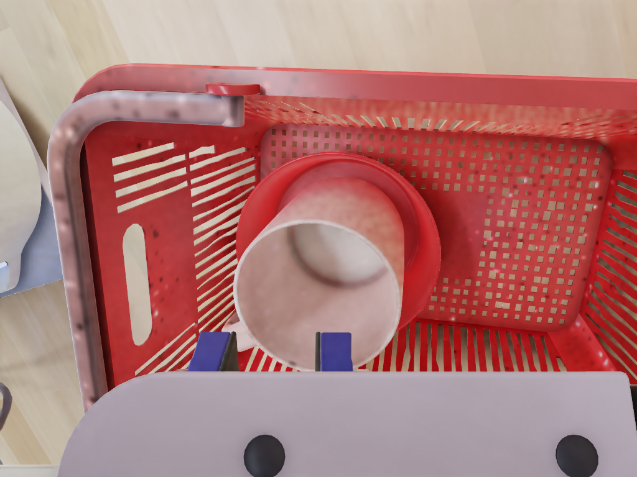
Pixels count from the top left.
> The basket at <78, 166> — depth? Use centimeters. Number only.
18.9
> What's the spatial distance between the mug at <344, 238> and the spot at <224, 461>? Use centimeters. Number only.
25.5
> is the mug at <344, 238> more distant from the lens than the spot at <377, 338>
Yes.
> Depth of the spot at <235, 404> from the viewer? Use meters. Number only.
0.074
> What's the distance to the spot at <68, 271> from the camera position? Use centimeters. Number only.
19.9
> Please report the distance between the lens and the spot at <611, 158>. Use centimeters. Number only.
28.8
